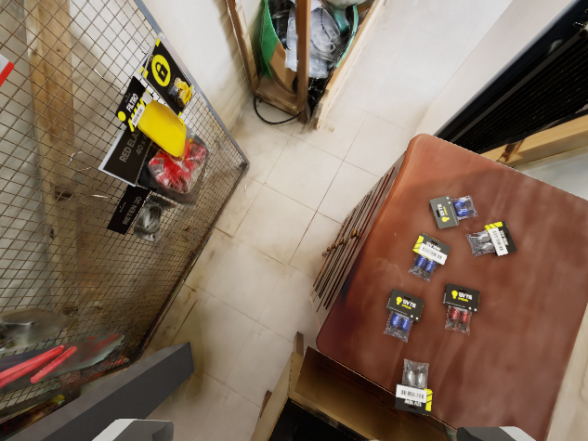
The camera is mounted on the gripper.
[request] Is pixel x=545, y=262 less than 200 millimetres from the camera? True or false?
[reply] false
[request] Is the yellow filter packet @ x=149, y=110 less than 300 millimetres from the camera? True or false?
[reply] false
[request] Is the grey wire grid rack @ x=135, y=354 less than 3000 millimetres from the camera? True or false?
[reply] true
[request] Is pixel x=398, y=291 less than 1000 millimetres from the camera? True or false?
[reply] true
